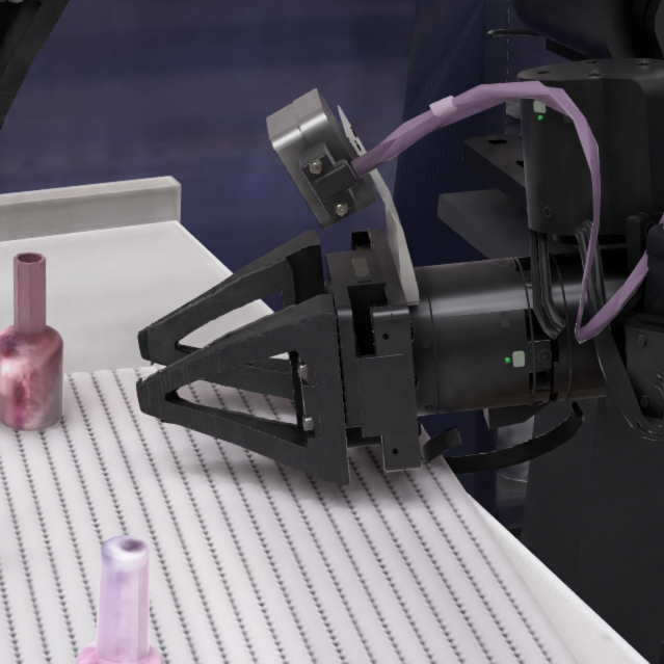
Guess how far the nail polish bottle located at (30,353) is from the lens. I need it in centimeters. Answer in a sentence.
The range from the camera to the nail polish bottle located at (30,353) is 79.0 centimetres.
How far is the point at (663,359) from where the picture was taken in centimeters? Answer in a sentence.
Relative to the camera, the point at (663,359) sits at a depth of 71.1 centimetres.
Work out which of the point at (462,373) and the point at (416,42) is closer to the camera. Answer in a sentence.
In the depth comparison of the point at (462,373) and the point at (416,42), the closer one is the point at (462,373).
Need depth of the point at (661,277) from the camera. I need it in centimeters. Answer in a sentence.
Looking through the camera, the point at (661,277) is about 72.4 centimetres away.
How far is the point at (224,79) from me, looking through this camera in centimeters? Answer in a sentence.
Seen from the camera, the point at (224,79) lies at a depth of 137.7 centimetres.
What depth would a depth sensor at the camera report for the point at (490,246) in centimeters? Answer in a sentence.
Seen from the camera, the point at (490,246) lies at a depth of 99.2 centimetres.
